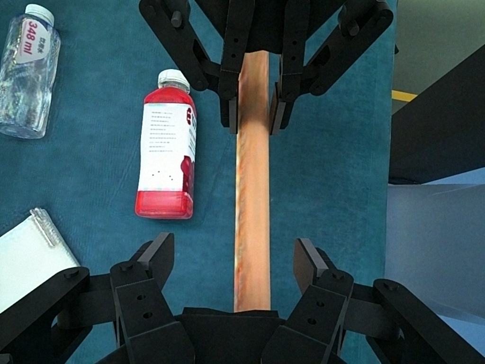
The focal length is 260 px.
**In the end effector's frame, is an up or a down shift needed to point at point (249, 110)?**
up

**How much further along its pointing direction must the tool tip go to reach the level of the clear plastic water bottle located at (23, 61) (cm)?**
21.0

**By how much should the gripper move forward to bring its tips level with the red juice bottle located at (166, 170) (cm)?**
15.4

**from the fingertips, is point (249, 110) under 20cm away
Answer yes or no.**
yes

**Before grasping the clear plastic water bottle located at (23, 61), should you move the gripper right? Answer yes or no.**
no

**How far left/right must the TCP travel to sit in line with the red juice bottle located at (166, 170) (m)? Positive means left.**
0.081

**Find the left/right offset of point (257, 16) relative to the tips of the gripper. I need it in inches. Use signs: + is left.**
-0.5

